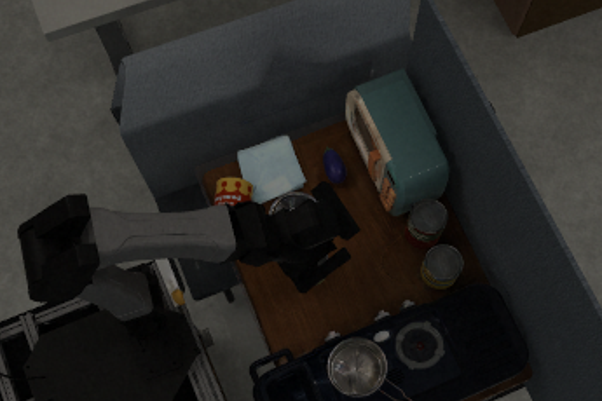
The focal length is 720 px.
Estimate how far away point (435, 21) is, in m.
1.108
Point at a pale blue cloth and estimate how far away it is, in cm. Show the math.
Location: (281, 168)
Endpoints: (262, 146), (280, 195)
Size in pixels = sqrt((280 - 262)**2 + (195 - 146)**2) = 52 px
Actual size ~ 10.2 cm
Depth = focal length * actual size / size in pixels = 720 * 10.2 / 52 = 141.2 cm
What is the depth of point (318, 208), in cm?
99.8
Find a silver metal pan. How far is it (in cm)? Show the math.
Location: (365, 372)
Endpoints: (346, 395), (387, 369)
Size in pixels = sqrt((387 - 346)**2 + (395 - 369)**2) = 49 px
Actual size ~ 8.2 cm
Depth = focal length * actual size / size in pixels = 720 * 8.2 / 49 = 120.5 cm
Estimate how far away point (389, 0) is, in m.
1.354
